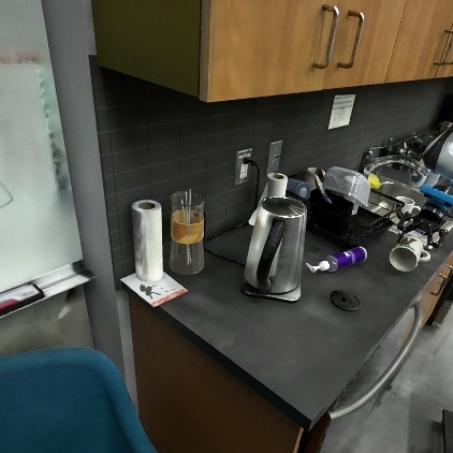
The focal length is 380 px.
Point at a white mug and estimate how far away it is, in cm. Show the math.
Pixel: (397, 258)
Edges: (391, 265), (422, 244)
Apparent size = sqrt((422 - 391)^2 + (265 - 244)^2) = 37 px
True size: about 11.0 cm
Distance = focal length * true size / apparent size = 380 * 11.0 / 37 = 113.0 cm
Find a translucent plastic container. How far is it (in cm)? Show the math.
Pixel: (359, 181)
Edges: (326, 172), (369, 194)
Apparent size = sqrt((369 - 326)^2 + (194 - 172)^2) = 48 px
True size: about 17.6 cm
Distance = focal length * true size / apparent size = 380 * 17.6 / 48 = 139.3 cm
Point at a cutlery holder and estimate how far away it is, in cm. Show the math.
Pixel: (341, 204)
Edges: (321, 227), (336, 194)
Apparent size = sqrt((336 - 321)^2 + (227 - 194)^2) = 36 px
True size: about 12.2 cm
Distance = focal length * true size / apparent size = 380 * 12.2 / 36 = 128.8 cm
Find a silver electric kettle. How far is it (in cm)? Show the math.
Pixel: (285, 254)
Edges: (270, 293), (282, 196)
Apparent size = sqrt((282 - 270)^2 + (293 - 196)^2) = 98 px
True size: about 25.1 cm
Distance = focal length * true size / apparent size = 380 * 25.1 / 98 = 97.3 cm
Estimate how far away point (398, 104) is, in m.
2.027
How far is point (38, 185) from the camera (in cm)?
88.8
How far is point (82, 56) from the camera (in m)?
0.735
